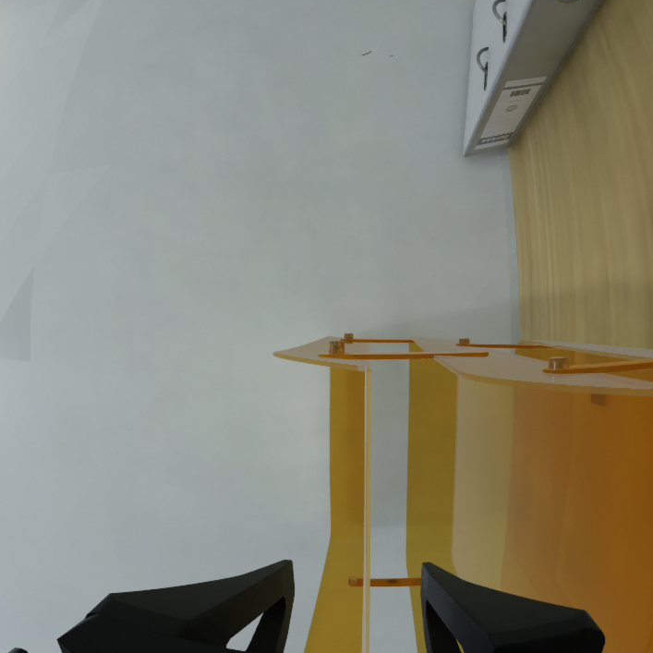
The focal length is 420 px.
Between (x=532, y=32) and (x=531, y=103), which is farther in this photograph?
(x=531, y=103)

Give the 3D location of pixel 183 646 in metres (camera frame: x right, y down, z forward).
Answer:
(-0.024, 0.050, 0.050)

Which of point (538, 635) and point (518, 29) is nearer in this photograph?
point (538, 635)

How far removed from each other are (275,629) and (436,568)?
5.1 cm

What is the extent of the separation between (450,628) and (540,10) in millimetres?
360

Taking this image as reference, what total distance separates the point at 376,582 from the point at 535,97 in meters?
0.54

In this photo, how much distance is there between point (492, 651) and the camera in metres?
0.05

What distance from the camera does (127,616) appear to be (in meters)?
0.06

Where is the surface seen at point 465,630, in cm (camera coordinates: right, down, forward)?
(2.4, 6.0, 6.4)

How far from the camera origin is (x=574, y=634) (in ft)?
0.15

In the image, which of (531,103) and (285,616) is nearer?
(285,616)

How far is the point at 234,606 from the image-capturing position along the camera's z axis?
75mm

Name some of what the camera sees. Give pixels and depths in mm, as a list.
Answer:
- grey lever arch binder (541, 10): 220 mm

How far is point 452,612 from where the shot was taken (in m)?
0.07

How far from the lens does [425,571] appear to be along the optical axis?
0.360 ft

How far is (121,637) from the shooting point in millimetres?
50

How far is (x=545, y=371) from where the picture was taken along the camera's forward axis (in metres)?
0.14

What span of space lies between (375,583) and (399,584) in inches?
0.97
